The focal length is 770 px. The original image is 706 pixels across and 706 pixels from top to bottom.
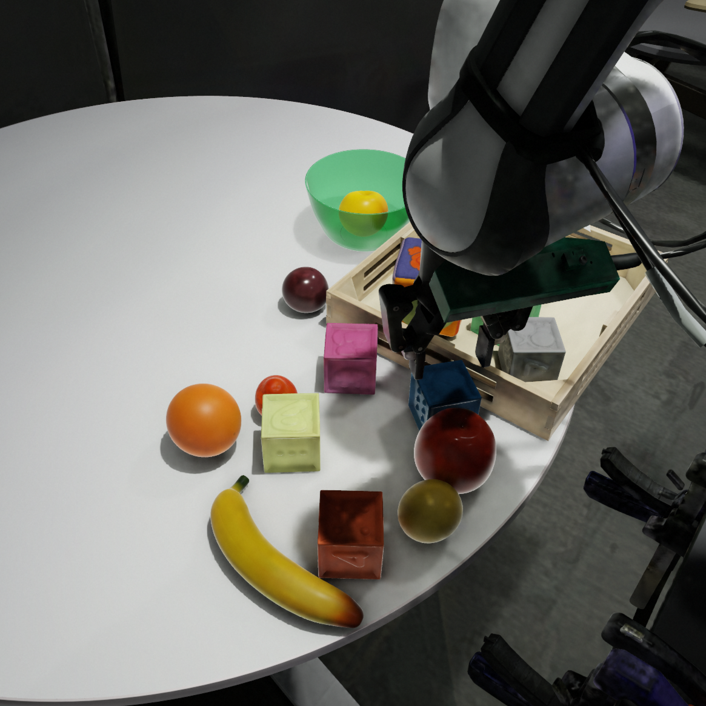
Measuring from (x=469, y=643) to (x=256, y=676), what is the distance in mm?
876

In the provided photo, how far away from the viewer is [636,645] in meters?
0.53

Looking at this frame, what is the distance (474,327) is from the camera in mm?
878

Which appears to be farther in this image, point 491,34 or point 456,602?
point 456,602

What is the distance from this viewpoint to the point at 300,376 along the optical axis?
0.83 metres

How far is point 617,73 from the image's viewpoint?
45.2 centimetres

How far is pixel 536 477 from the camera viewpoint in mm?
743

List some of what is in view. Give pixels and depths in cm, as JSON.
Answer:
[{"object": "yellow fruit", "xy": [425, 523], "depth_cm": 65.2}, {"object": "red-orange toy cube", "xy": [360, 533], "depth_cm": 63.7}, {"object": "dark purple plum", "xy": [309, 293], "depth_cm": 87.8}, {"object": "light green cube", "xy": [280, 426], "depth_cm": 71.5}, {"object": "banana", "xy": [345, 611], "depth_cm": 61.4}, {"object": "orange fruit", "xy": [205, 417], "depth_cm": 70.7}]

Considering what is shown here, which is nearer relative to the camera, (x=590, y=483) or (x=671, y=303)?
(x=671, y=303)

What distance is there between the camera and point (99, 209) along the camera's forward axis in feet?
3.47

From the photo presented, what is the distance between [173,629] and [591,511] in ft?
3.83

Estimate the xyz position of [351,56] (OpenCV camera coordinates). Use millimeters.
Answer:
(-5, -814, 2115)

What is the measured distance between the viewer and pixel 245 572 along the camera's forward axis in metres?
0.64

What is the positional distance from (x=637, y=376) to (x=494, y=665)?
1.42m

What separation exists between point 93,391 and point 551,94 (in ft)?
1.99

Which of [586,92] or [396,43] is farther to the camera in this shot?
[396,43]

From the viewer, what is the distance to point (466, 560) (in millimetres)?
679

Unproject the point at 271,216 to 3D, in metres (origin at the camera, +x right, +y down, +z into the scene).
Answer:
(-0.112, -0.187, 1.052)
